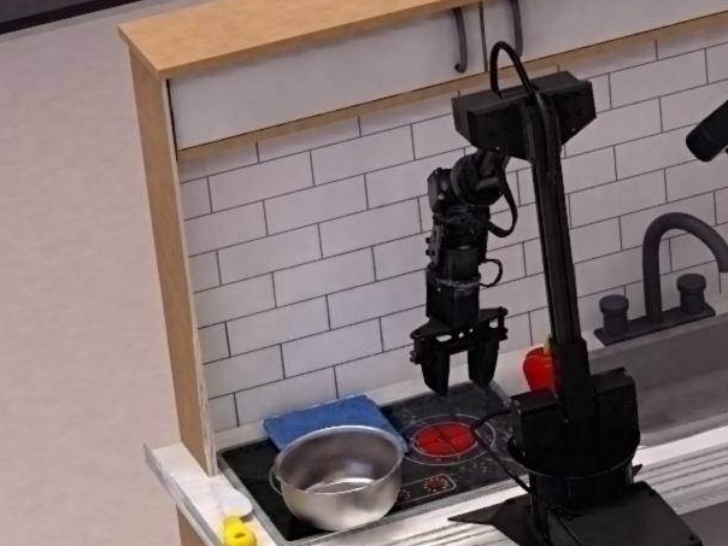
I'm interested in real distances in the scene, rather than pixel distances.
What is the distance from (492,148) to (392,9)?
0.921 feet

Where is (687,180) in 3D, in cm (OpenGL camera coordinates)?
(30.3, 8.7, -399.6)

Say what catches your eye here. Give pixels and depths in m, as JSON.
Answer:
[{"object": "silver pot", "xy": [330, 488], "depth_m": 3.802}]

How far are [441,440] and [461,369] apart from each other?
137 mm

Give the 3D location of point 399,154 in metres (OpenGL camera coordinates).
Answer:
(0.032, 0.107, -3.871)

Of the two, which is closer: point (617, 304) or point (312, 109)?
point (312, 109)

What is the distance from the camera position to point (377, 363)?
12.973ft

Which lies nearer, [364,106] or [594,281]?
[364,106]

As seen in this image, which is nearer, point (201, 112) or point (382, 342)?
point (201, 112)

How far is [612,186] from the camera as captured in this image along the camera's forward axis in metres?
3.97

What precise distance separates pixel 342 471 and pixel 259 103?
345 mm

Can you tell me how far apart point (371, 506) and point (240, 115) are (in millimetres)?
359

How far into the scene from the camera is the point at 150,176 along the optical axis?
3.77 m

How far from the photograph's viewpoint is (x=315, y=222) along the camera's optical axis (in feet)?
12.69

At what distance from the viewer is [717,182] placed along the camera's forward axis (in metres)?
4.01

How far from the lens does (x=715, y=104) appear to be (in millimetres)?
3973

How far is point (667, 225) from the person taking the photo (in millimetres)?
3944

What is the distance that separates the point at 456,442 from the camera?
3855mm
